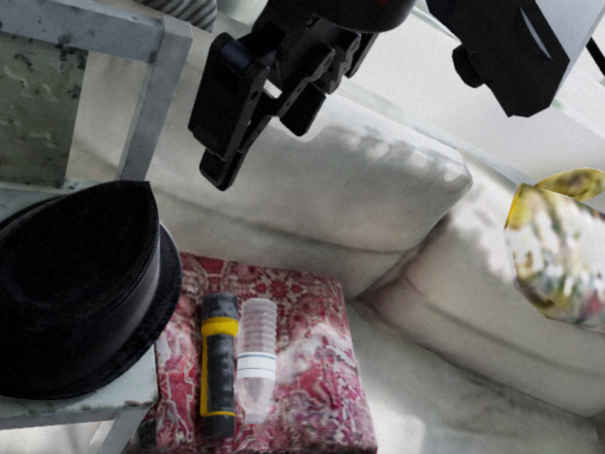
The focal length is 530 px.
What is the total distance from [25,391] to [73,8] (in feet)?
1.124

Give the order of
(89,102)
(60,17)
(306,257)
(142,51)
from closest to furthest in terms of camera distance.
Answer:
(60,17), (142,51), (89,102), (306,257)

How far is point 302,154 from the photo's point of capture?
2.905ft

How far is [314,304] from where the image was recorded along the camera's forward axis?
972 millimetres

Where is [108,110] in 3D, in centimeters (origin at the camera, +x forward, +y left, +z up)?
(78.0, 29.0, 17.4)

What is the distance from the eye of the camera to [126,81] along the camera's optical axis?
75.6 centimetres

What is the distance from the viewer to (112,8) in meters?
0.478

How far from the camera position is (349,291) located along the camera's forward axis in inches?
46.57

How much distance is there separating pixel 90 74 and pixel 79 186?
7.76 inches

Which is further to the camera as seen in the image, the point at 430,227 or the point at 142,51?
the point at 430,227

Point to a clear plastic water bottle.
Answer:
(261, 330)

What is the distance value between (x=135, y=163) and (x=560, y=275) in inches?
28.91

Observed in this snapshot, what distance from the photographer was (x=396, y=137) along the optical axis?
92.7 centimetres

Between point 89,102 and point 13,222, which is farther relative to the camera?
point 89,102

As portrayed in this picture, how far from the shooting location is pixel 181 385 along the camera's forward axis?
2.517 ft

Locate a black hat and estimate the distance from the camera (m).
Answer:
(59, 276), 0.463 m

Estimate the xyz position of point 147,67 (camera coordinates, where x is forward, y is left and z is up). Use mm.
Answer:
(543, 161, 165)

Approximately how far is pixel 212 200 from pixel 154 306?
36.1 centimetres

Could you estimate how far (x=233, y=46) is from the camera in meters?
0.218
